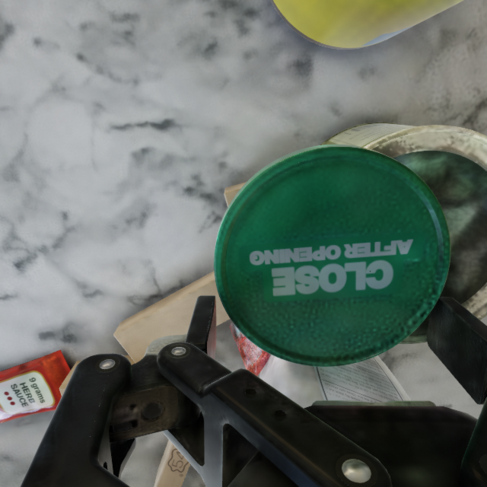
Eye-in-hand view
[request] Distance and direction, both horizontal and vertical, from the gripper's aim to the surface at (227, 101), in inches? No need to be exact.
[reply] left by 2 inches, up by 3 inches
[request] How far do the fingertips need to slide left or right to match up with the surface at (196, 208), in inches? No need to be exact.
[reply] left by 2 inches
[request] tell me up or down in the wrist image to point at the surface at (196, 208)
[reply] up
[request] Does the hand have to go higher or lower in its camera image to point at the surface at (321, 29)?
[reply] up
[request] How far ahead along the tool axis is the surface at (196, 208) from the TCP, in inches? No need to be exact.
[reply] about 2 inches
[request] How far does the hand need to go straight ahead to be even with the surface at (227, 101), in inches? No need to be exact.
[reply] about 2 inches
